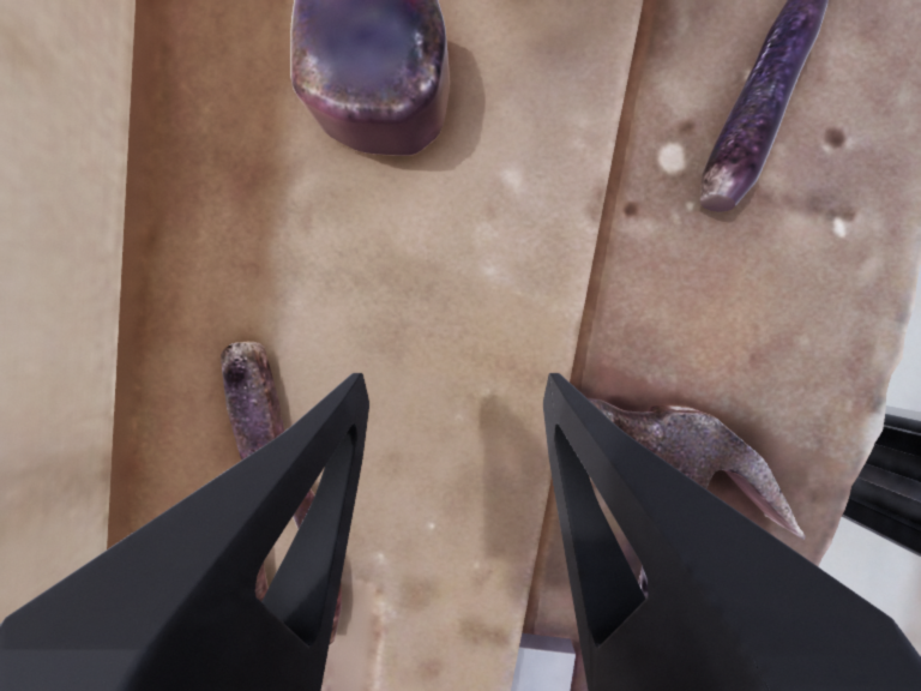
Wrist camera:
- Which is nearer the gripper: the spot at pixel (873, 469), or the pliers near (246, 367)?
= pliers near (246, 367)
- Q: how far are the fingertips from the spot at pixel (65, 146), in mm?
= 176
- Is the spot at pixel (124, 170) inside 300mm of the manipulator's finger tips?
= yes
- I need to know whether the dark purple screwdriver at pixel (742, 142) is less than 300mm from the hand's fingertips.
= yes
